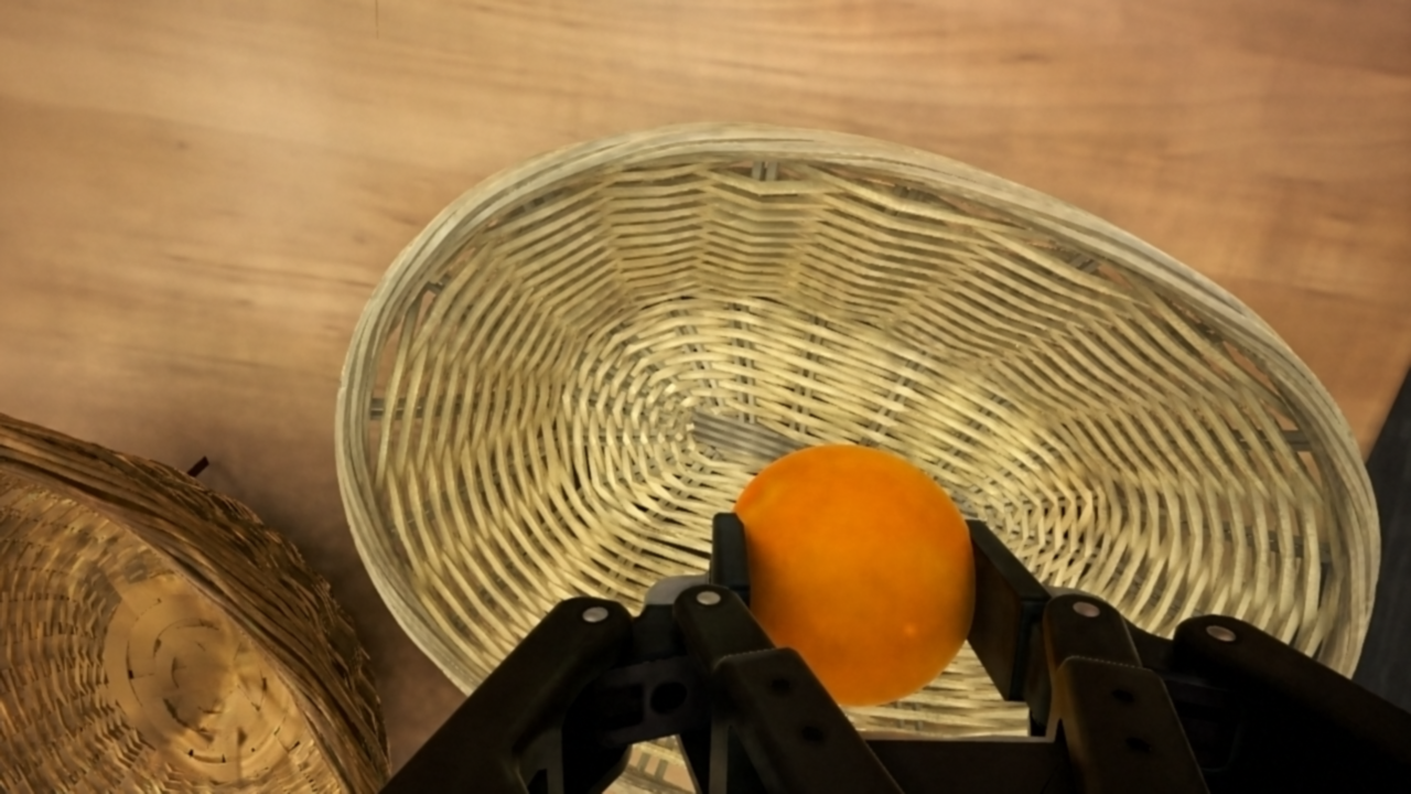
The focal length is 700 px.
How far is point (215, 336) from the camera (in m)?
0.202
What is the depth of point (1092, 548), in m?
0.198
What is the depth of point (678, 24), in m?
0.174
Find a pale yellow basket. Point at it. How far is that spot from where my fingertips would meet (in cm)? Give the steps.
Where the fingertips would meet: pixel (842, 547), depth ≈ 16.6 cm
Pale yellow basket: pixel (679, 240), depth ≈ 16.2 cm
Ahead = object depth − fingertip depth = 16.2 − 16.6 = -0.4 cm
Right of the fingertips ≈ -3.8 cm
Down from the fingertips ≈ -7.2 cm
Total distance = √(ahead² + right² + down²) = √((-0.4)² + (-3.8)² + (-7.2)²) = 8.2 cm
